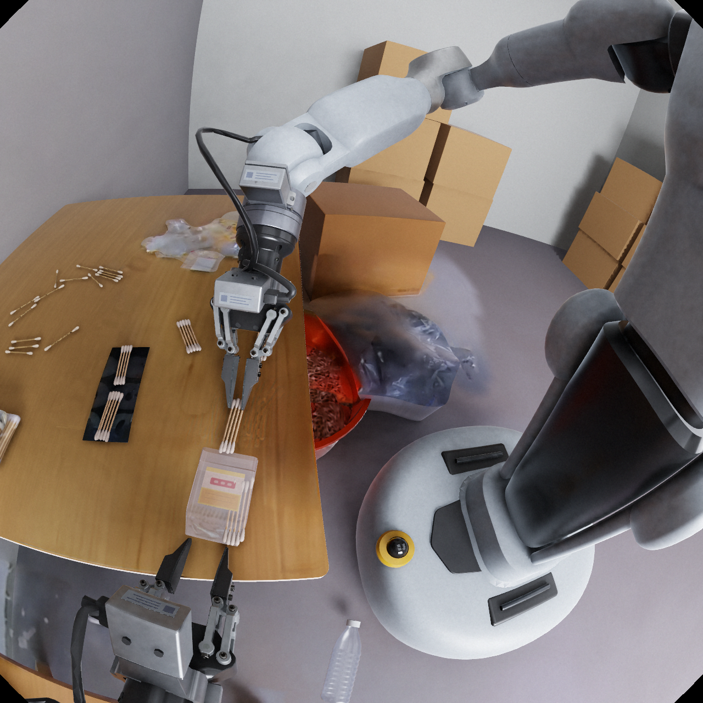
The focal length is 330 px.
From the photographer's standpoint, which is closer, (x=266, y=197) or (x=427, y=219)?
(x=266, y=197)

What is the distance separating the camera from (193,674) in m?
0.114

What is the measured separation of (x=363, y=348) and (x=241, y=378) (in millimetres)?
483

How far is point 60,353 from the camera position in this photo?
1.136 feet

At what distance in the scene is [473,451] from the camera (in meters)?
0.683

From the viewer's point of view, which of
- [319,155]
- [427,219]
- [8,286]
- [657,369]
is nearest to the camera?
[657,369]

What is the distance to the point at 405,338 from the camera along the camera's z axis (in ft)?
2.863

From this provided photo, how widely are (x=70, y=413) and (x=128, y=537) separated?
0.179 m

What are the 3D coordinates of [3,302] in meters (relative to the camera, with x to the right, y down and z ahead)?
(-0.674, -0.095, 0.373)

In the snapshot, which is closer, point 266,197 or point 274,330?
point 266,197

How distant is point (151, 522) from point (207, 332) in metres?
0.271

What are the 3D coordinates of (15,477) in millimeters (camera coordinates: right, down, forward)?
(-385, 145, 214)

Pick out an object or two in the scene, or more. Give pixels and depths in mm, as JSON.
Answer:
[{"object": "clear water bottle", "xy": [336, 678], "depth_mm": 440}, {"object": "black rectangular sheet", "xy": [139, 355], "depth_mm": 380}, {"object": "translucent plastic bag", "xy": [385, 333], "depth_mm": 921}, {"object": "clear bag", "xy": [224, 504], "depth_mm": 276}]

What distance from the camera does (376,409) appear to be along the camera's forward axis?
103.0cm

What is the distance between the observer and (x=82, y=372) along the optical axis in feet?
1.111

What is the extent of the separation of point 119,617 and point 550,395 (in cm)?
46.2

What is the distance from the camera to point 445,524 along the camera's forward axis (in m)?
0.549

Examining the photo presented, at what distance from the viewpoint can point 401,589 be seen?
462mm
